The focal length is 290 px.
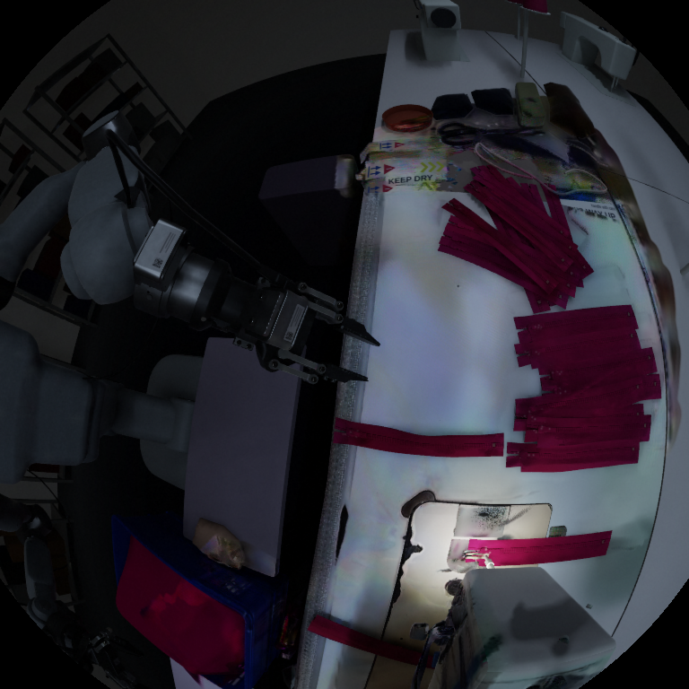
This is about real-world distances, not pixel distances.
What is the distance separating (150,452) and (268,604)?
827mm

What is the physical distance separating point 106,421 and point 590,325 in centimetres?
111.0

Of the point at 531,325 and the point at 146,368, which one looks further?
the point at 146,368

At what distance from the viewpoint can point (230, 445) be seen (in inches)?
28.09

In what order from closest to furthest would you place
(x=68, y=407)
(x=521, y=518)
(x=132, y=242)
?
(x=132, y=242), (x=521, y=518), (x=68, y=407)

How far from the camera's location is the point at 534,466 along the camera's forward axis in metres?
0.273

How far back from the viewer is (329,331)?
4.074ft

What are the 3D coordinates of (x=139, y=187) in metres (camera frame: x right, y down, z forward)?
(-0.221, -0.170, 0.220)

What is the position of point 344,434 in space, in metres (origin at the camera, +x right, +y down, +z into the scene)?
(-0.001, 0.113, 0.347)

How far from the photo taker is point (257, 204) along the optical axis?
64.41 inches

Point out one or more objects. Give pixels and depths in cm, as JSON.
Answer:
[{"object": "pink zipper", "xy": [479, 222], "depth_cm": 37.9}]

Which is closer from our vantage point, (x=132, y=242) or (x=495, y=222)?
(x=132, y=242)

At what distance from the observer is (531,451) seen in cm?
28.0

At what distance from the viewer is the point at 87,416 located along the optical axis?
41.9cm

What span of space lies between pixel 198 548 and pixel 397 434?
754 mm

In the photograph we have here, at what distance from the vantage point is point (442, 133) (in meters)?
0.456

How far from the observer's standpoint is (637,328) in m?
0.270

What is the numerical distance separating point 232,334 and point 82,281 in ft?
4.142
